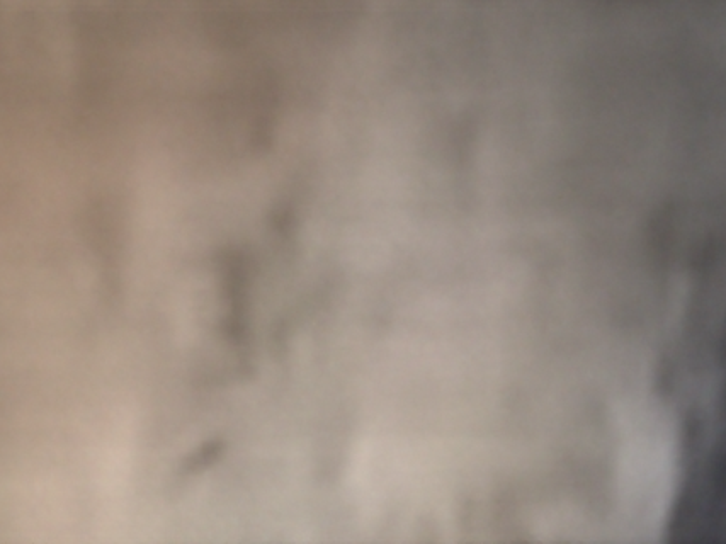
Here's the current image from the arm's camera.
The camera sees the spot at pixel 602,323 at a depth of 7.2 centimeters.
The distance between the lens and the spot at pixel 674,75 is 6.6 centimeters.
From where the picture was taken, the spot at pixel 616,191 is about 6.8 centimeters away.
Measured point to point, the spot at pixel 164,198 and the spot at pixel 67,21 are 1.3 centimeters apart.
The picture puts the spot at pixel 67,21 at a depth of 6.4 centimeters.
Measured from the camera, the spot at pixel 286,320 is 7.1 centimeters away.
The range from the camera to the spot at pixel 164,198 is 6.8 centimeters.
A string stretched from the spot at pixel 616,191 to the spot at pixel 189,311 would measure 3.1 centimeters.
